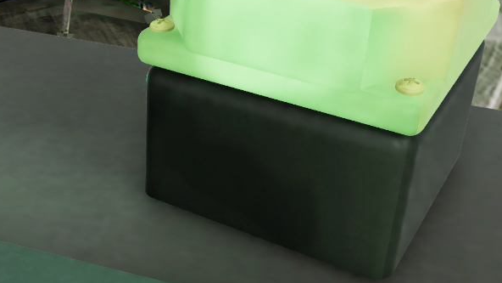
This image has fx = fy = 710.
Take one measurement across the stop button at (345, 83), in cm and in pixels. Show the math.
Physical size ≈ 9.4 cm
Edge pixels: (145, 28), (467, 118)
Size in the image = √((467 − 145)² + (118 − 28)²) = 334 px
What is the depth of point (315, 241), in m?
0.181
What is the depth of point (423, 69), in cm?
16.2
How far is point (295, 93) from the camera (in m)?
0.167
